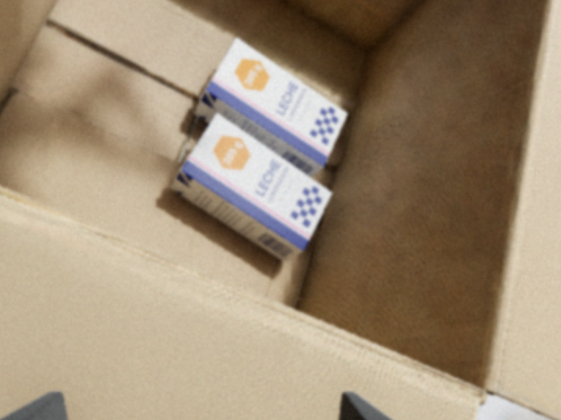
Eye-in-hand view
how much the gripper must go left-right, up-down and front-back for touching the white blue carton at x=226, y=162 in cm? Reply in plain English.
0.1 cm right, 0.0 cm up and 29.3 cm forward in the gripper frame.

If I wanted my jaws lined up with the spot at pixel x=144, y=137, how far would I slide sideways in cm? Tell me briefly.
Roughly 6.8 cm left.

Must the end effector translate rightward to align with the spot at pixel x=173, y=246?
no

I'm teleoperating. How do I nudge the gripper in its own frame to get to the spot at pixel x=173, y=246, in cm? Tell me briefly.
Go 4.3 cm left, 6.5 cm down and 27.8 cm forward.

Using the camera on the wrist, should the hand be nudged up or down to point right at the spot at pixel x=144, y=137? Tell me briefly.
Up in the wrist-cam view.

